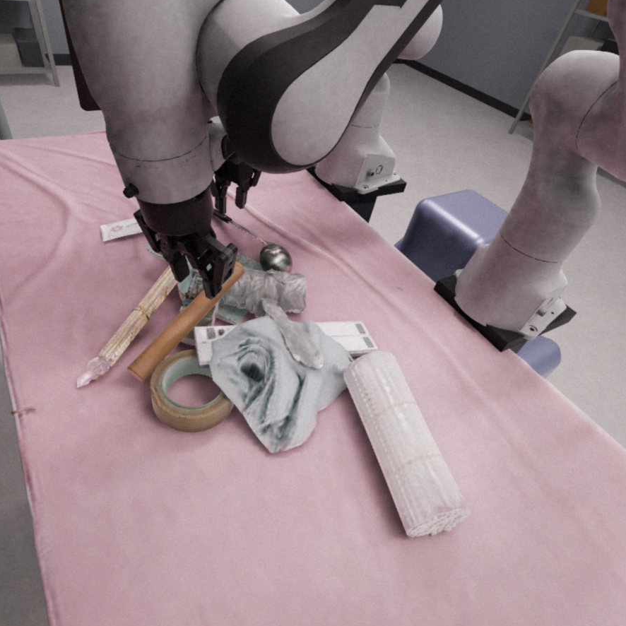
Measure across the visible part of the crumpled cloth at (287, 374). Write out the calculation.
True span ≈ 16.2 cm
Edges: (245, 321), (317, 412)
Apparent span = sqrt((317 - 245)^2 + (412 - 321)^2) = 116 px
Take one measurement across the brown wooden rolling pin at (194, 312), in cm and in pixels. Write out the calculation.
True span ≈ 21.9 cm
Edges: (133, 375), (241, 265)
Apparent span = sqrt((241 - 133)^2 + (375 - 265)^2) = 154 px
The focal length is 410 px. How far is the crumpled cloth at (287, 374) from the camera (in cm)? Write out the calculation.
Depth = focal length * true span / apparent span = 410 * 16.2 / 116 = 57.3 cm
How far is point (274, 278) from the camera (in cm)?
65.9
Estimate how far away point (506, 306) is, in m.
0.689
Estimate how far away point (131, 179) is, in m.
0.370
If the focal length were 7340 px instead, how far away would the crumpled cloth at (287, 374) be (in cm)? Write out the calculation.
Depth = focal length * true span / apparent span = 7340 * 16.2 / 116 = 1025.1 cm
